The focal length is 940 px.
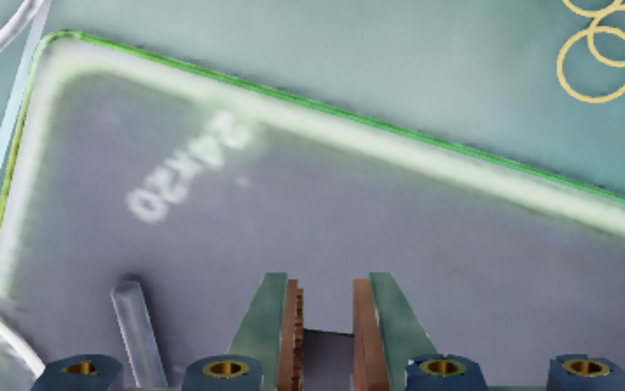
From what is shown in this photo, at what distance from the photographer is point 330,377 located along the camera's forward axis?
18.0 centimetres

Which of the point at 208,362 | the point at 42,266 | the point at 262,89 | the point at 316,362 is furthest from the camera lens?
the point at 42,266

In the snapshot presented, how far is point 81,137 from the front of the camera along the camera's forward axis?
10.15 inches

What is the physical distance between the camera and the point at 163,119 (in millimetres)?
256

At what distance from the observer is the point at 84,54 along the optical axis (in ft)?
0.81

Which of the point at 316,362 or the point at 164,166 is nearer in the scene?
the point at 316,362

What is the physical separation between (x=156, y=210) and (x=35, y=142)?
1.49 inches

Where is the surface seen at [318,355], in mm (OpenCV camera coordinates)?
(1, 30, 179)

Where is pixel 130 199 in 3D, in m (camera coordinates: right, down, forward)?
(-0.052, 0.001, 0.266)

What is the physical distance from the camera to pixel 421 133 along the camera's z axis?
26.0cm

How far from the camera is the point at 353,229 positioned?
27.2 centimetres

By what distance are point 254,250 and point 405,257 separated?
4.5cm

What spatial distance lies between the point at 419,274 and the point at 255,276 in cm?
4.9

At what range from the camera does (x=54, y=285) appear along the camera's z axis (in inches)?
10.91

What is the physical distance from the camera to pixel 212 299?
28.0 cm

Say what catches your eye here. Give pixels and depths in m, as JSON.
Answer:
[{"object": "black pen", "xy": [138, 353], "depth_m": 0.277}]

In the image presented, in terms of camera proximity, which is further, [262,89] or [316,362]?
[262,89]

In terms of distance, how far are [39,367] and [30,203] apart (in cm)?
5.3
